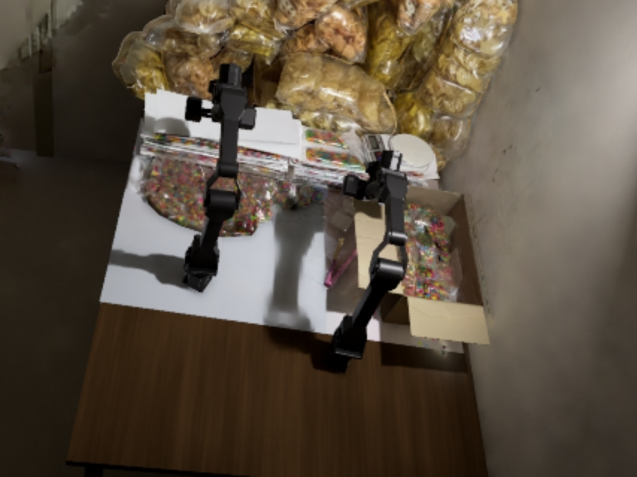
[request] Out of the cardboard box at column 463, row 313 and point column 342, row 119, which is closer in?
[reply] the cardboard box at column 463, row 313
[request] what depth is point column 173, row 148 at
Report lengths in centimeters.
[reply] 203 centimeters
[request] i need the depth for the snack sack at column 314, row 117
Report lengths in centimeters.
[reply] 218 centimeters
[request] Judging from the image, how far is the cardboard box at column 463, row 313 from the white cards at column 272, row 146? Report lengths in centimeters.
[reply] 77 centimeters
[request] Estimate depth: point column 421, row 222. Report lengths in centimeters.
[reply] 215 centimeters
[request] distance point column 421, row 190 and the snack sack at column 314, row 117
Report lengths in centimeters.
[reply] 43 centimeters
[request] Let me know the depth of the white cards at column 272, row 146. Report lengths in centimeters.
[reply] 205 centimeters
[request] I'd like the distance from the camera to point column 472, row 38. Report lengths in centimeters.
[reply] 208 centimeters
